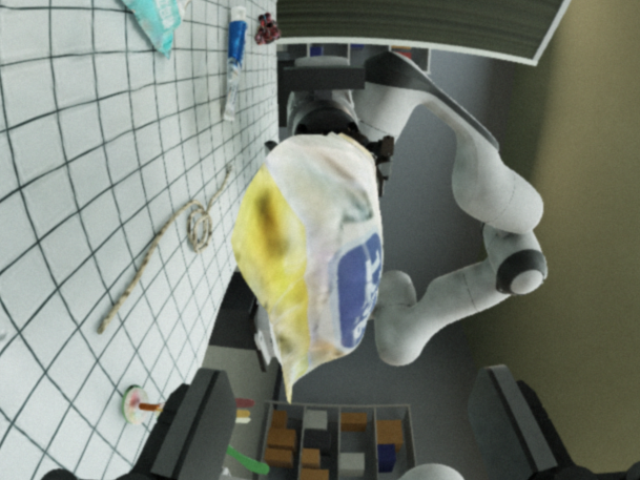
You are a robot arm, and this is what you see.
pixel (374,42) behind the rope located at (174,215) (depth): 29 inches
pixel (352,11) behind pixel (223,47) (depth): 20 inches
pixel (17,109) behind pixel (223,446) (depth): 2 inches
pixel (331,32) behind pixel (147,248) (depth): 30 inches
